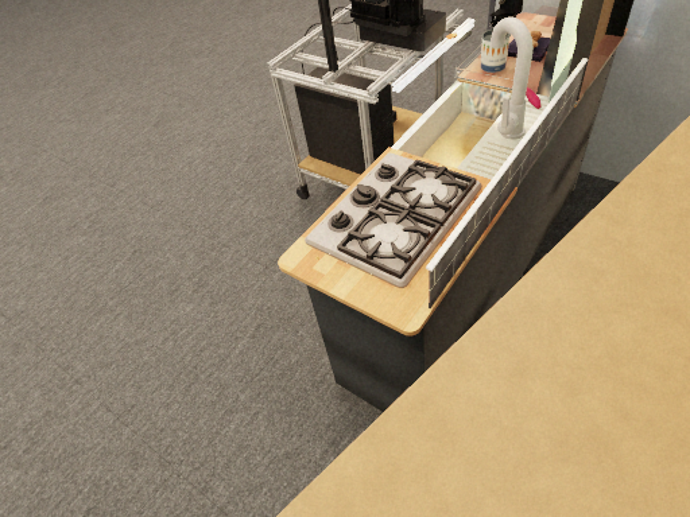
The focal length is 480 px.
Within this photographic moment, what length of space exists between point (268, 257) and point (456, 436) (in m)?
1.226

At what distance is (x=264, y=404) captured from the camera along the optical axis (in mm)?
1260

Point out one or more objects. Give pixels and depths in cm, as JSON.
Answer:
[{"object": "tap spout", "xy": [503, 27], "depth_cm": 90.4}, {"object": "soup can", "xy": [492, 55], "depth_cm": 115.4}, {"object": "knob", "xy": [364, 191], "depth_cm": 91.3}]

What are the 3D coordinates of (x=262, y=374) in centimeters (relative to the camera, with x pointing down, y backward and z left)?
(31.7, -131.8, 22.5)

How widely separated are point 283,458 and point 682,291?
0.937 m

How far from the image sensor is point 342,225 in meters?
0.880

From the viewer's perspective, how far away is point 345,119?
1417 millimetres

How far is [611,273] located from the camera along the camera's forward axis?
0.533 metres

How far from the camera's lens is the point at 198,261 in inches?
64.19

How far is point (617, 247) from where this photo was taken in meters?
0.556

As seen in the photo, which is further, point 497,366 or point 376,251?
point 376,251

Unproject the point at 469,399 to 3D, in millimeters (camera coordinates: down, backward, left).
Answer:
(134, -460, -118)

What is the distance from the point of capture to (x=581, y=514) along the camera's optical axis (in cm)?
38.6

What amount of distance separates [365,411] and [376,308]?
1.746 ft

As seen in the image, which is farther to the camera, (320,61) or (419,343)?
(320,61)

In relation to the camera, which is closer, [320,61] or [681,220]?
[681,220]

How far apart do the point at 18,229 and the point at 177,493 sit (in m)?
1.311

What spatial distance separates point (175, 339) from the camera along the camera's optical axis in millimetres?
1431
